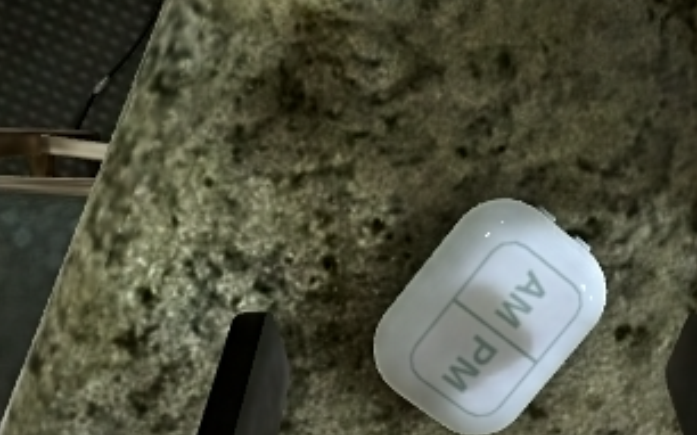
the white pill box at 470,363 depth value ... 14.2 cm.
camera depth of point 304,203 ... 16.3 cm.
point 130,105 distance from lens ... 16.8 cm.
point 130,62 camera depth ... 114.2 cm.
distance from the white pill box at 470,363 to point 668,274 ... 6.6 cm.
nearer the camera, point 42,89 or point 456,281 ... Point 456,281.
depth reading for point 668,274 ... 15.7 cm.
